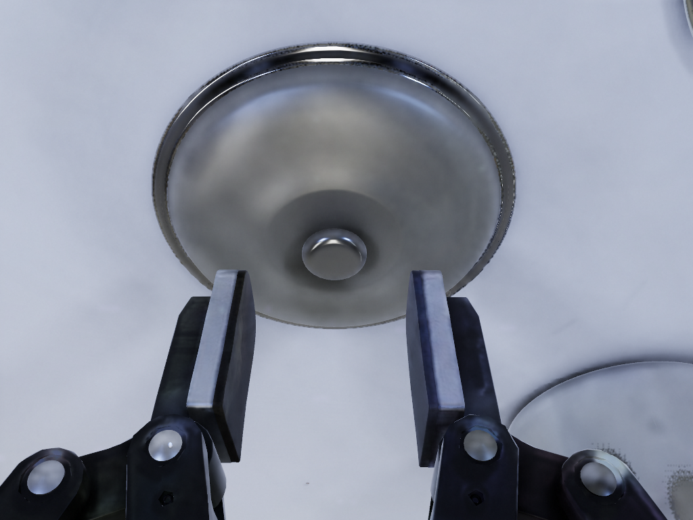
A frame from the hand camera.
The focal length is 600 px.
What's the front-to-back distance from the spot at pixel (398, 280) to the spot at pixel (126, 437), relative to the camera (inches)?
3.1
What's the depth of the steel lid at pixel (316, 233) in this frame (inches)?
5.7
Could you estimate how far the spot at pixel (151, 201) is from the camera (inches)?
6.2
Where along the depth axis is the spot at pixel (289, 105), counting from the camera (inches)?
5.1
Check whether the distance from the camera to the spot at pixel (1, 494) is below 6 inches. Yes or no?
Yes.
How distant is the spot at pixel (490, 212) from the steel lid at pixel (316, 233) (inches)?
1.8
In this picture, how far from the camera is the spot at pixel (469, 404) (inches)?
4.3
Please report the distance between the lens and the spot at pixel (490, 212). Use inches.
6.0
